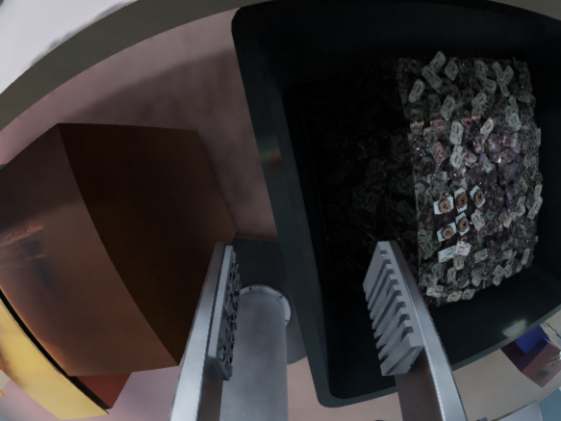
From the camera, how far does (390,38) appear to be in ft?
0.823

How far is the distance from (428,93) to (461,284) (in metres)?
0.274

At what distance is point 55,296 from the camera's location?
271mm

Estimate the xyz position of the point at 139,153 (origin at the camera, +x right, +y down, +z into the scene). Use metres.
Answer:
(-0.227, -0.091, 0.390)

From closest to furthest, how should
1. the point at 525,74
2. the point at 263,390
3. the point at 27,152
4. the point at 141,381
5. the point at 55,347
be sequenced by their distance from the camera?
the point at 27,152 < the point at 525,74 < the point at 55,347 < the point at 263,390 < the point at 141,381

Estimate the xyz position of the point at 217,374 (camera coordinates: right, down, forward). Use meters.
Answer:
(-0.017, 0.045, 0.065)

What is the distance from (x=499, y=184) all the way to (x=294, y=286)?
330 mm

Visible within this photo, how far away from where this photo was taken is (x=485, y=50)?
0.280 meters

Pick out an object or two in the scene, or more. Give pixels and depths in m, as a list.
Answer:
- brown box (60, 229): 0.247 m

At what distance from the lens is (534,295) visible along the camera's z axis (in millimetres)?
303

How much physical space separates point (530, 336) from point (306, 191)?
3.103ft

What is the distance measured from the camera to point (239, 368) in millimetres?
509

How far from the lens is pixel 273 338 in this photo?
63.5 cm

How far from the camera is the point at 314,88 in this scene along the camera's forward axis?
0.369 metres

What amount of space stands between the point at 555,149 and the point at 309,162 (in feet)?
1.400

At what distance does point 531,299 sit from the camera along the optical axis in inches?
11.81

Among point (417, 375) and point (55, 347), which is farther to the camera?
point (55, 347)

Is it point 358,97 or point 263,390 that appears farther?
point 263,390
